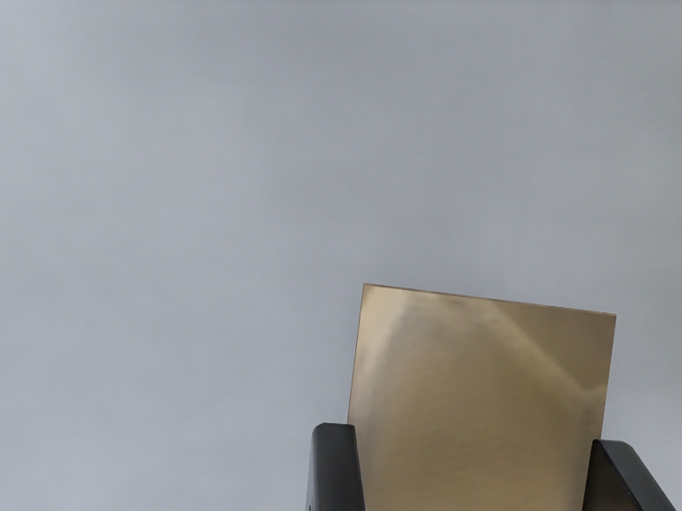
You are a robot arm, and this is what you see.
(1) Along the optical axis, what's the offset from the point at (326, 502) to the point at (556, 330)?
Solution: 0.023 m
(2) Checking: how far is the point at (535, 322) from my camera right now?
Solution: 0.159 m
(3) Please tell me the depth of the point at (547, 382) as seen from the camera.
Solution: 0.161 m
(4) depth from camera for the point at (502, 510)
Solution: 0.166 m
